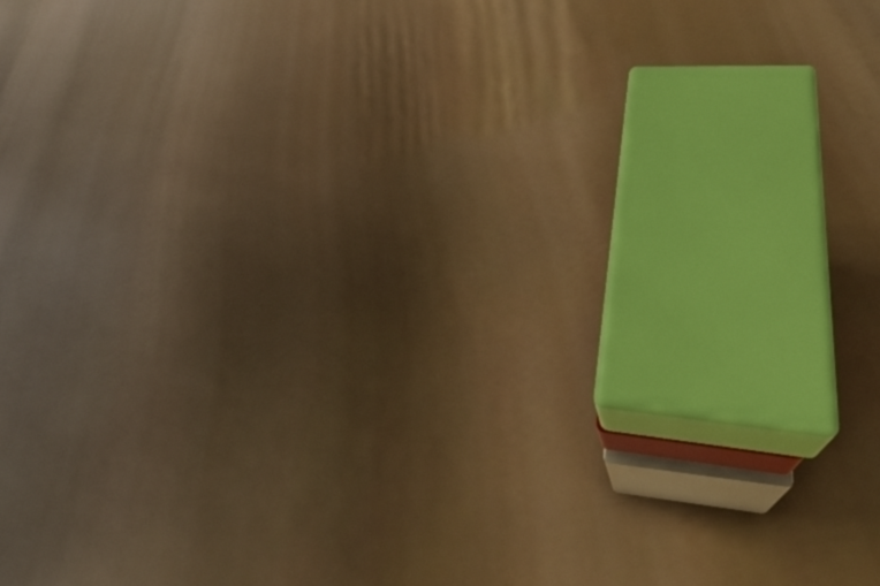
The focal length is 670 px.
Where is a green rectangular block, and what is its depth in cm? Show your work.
Pixel: (748, 212)
Edge pixels: (716, 65), (716, 445)
Apparent size = 445 - 65 = 380 px
True size ≈ 6.0 cm
Depth = focal length · true size / apparent size = 670 · 6.0 / 380 = 10.6 cm
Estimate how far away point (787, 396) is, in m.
0.084
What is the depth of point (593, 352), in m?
0.155
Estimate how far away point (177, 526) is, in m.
0.154
